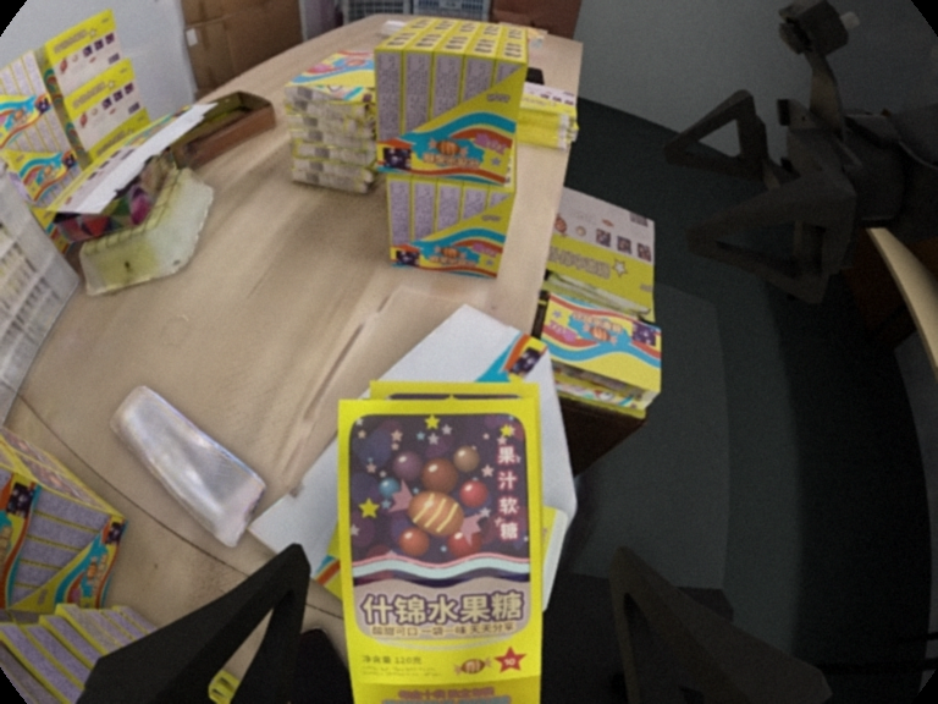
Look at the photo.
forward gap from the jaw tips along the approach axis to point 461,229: 17 inches
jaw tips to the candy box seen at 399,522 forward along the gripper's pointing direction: 2 inches
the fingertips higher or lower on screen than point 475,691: higher
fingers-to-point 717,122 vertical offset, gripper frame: up 7 inches
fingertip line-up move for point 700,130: right 6 inches; up 6 inches
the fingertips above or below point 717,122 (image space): below
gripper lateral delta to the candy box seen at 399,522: left 1 inch
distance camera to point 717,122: 7 inches
